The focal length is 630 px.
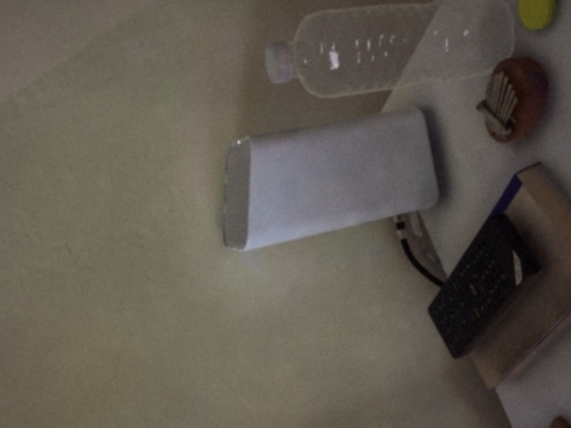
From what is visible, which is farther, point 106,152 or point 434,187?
point 106,152

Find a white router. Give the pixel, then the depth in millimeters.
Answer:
(372, 151), 604 millimeters

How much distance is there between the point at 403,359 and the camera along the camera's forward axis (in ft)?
2.21

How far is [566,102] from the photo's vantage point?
18.17 inches

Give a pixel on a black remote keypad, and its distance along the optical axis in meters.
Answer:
(465, 304), 0.546 meters

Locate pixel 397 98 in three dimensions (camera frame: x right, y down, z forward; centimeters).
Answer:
(12.3, -12.7, 69.2)

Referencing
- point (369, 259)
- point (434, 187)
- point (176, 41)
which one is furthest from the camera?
point (176, 41)

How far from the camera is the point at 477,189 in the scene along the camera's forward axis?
586 mm

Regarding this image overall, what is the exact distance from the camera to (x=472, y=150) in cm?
58.1

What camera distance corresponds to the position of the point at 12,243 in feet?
2.11

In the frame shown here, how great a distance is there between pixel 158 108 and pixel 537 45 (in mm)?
424

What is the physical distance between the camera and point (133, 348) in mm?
625

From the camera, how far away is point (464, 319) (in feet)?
1.81

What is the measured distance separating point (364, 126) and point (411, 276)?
201 millimetres

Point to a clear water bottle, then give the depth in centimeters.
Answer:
(463, 44), 47.6 centimeters

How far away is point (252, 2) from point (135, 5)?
0.15m

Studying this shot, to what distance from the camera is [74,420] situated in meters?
0.59

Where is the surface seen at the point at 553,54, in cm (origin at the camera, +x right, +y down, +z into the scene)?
(19.8, -11.8, 46.4)

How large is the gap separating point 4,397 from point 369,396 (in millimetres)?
352

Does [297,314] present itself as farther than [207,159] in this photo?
No
